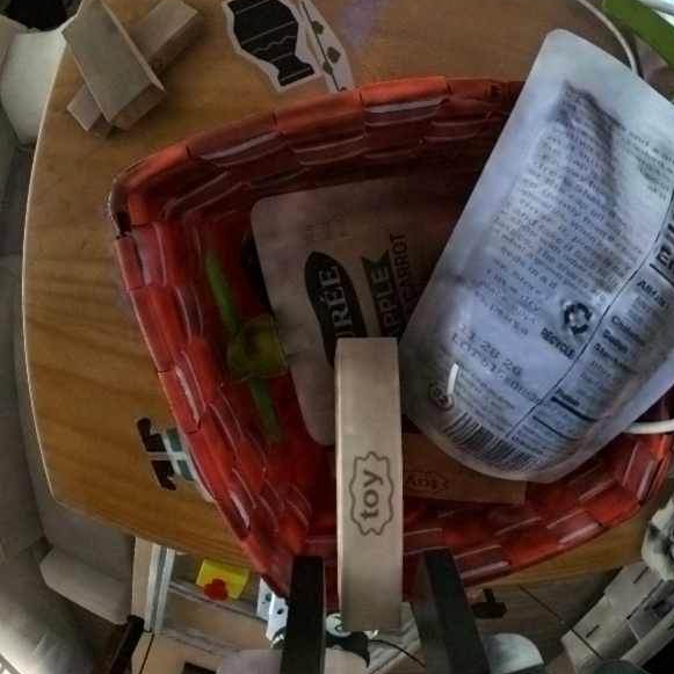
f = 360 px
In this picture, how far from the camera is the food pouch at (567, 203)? 5.7 cm
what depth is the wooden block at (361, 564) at 7.4 cm
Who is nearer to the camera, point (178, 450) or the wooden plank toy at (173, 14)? The wooden plank toy at (173, 14)
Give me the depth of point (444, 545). 10.6 cm
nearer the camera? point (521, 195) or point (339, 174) Point (521, 195)
